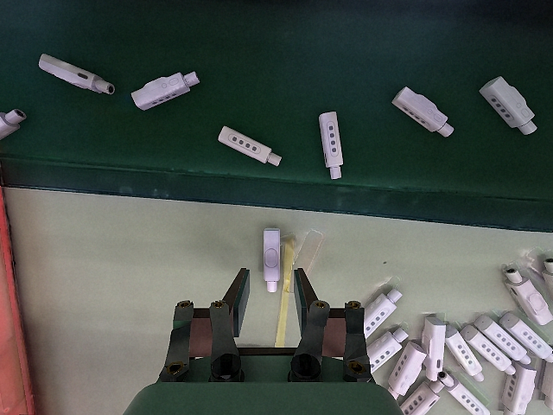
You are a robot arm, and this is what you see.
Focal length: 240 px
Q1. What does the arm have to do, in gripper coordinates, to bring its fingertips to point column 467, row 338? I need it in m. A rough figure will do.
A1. It's 0.18 m right, 0.06 m down and 0.01 m forward.

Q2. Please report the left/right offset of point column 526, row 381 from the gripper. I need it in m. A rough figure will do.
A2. From here, 0.23 m right.

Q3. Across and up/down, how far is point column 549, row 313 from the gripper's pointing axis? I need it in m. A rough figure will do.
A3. Go 0.25 m right and 0.04 m down.

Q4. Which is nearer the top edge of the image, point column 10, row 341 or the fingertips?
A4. The fingertips are closer to the top edge than point column 10, row 341.

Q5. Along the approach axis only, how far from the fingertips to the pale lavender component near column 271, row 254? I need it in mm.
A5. It's 11 mm.

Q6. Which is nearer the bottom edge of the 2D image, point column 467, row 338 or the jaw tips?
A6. Point column 467, row 338 is nearer the bottom of the 2D image than the jaw tips.

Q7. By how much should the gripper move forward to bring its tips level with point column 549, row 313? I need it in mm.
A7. Estimated 12 mm.

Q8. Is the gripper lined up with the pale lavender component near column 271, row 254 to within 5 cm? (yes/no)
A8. yes

